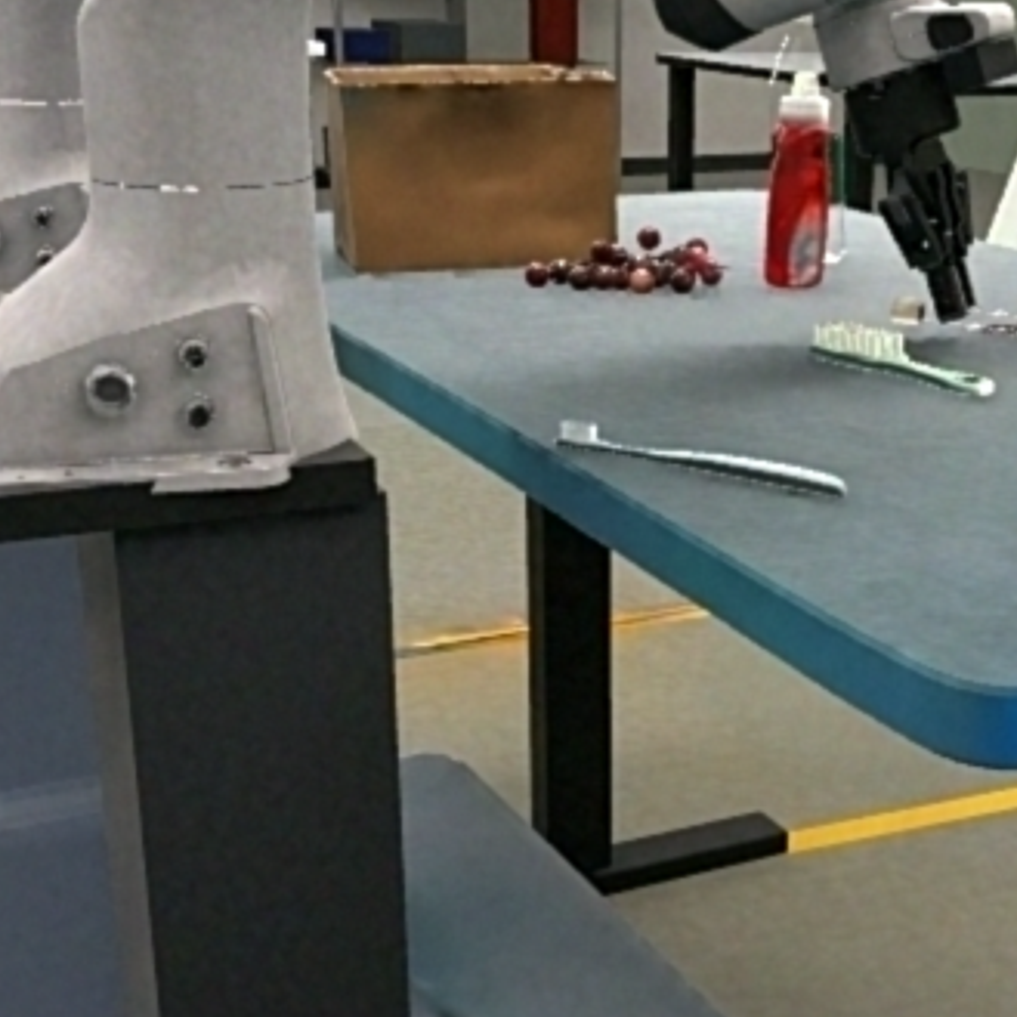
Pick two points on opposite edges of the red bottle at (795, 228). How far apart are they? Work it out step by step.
Physical size ~ 12.8 cm
Edges: (795, 126), (795, 286)
Size in the image = 286 - 126 = 160 px
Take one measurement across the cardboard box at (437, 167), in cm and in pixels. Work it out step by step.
Physical size ~ 24.5 cm
Edges: (331, 172), (614, 161)
Size in the image = sqrt((614 - 331)**2 + (172 - 161)**2) = 283 px
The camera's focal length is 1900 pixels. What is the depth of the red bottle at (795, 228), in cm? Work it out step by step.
Depth = focal length * physical size / size in the image = 1900 * 12.8 / 160 = 152.0 cm
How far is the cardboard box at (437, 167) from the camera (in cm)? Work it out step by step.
Depth = focal length * physical size / size in the image = 1900 * 24.5 / 283 = 164.5 cm
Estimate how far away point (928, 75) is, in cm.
129.9
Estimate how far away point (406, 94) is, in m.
1.570
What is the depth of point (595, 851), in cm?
215.1
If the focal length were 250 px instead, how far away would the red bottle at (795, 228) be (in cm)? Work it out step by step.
Depth = focal length * physical size / size in the image = 250 * 12.8 / 160 = 20.0 cm
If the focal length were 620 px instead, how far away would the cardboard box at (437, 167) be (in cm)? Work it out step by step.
Depth = focal length * physical size / size in the image = 620 * 24.5 / 283 = 53.7 cm
